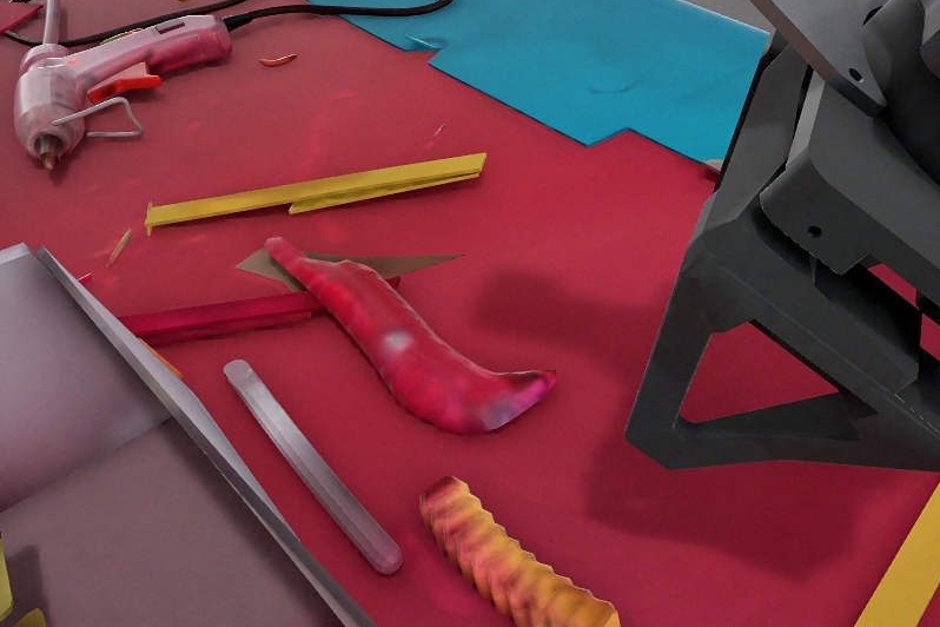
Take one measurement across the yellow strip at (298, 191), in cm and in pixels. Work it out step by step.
Actual size ≈ 14.7 cm
Edges: (147, 217), (483, 161)
Size in pixels = sqrt((483 - 147)^2 + (217 - 161)^2) = 341 px
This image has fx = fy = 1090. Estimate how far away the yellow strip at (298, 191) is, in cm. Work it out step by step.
Distance from the camera = focal length * actual size / size in pixels = 1090 * 14.7 / 341 = 47.0 cm
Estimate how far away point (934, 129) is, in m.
0.193
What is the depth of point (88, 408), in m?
0.340
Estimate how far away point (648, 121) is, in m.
0.504
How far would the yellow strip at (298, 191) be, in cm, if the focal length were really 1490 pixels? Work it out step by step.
Distance from the camera = focal length * actual size / size in pixels = 1490 * 14.7 / 341 = 64.2 cm
